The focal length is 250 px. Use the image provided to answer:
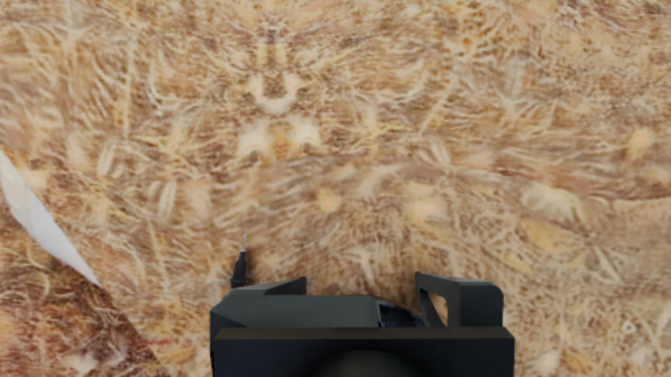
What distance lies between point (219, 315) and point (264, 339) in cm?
3.0

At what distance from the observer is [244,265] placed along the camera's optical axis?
0.19 metres

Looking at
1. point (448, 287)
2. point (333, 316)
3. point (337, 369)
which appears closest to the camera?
point (337, 369)

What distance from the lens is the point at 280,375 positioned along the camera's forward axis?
9.0 centimetres

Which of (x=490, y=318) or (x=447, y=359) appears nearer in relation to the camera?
(x=447, y=359)

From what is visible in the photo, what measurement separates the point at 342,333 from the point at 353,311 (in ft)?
0.05

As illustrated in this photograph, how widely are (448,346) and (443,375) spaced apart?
1.0 cm

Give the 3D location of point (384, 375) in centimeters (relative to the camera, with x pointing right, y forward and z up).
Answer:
(1.5, 7.7, -5.7)

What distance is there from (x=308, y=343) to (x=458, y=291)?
7.0 cm

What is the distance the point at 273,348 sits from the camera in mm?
89

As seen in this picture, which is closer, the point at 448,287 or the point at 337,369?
the point at 337,369

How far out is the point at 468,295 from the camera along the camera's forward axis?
0.11 m

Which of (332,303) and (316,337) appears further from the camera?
(332,303)

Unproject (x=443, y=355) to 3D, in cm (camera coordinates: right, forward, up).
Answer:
(3.7, 8.4, -5.7)

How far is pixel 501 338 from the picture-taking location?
82 mm

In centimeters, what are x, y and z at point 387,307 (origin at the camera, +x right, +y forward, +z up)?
(3.8, 17.8, -8.5)

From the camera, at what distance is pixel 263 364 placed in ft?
0.29

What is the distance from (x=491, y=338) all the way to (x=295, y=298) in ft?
0.25

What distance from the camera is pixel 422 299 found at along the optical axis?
0.551ft

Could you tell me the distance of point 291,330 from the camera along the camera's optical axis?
0.09 metres

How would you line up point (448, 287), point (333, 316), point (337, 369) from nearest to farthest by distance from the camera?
1. point (337, 369)
2. point (333, 316)
3. point (448, 287)

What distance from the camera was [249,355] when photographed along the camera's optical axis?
90 millimetres
